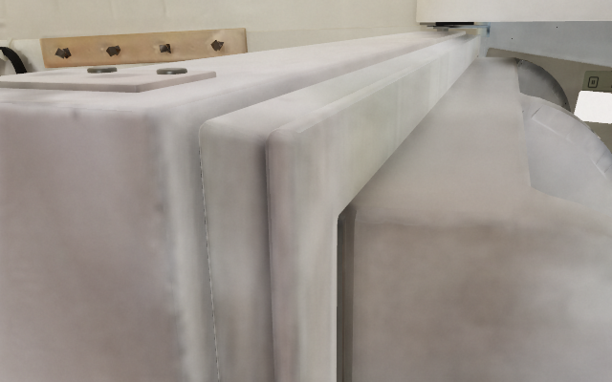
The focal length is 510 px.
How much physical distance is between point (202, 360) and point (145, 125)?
0.054 m

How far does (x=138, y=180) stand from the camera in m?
0.096

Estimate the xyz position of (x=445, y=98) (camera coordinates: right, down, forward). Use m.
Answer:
(0.085, -0.056, 0.313)

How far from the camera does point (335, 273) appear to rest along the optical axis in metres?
0.126

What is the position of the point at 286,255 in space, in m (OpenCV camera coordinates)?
(-0.004, 0.013, 0.101)

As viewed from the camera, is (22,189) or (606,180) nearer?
(22,189)

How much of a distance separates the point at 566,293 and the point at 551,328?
0.035ft

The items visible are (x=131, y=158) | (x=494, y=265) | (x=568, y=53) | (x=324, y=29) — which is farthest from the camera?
(x=324, y=29)

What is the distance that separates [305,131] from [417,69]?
0.135 meters

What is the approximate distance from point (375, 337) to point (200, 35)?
0.716 m

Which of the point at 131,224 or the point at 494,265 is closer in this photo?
the point at 131,224

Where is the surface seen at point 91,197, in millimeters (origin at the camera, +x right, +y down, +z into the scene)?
(-43, 1, 101)

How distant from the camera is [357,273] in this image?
0.136 m

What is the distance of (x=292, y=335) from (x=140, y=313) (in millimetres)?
32

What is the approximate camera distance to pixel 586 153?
0.302 m

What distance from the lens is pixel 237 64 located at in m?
0.186

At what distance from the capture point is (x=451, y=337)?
13.7cm

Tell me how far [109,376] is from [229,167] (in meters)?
0.058

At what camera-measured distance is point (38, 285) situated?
0.378 feet

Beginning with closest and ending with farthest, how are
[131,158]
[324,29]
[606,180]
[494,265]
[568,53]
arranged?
[131,158]
[494,265]
[606,180]
[568,53]
[324,29]

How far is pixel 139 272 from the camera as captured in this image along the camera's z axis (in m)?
0.103

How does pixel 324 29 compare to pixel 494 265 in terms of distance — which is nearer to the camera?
pixel 494 265

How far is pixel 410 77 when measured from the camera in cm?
20.1
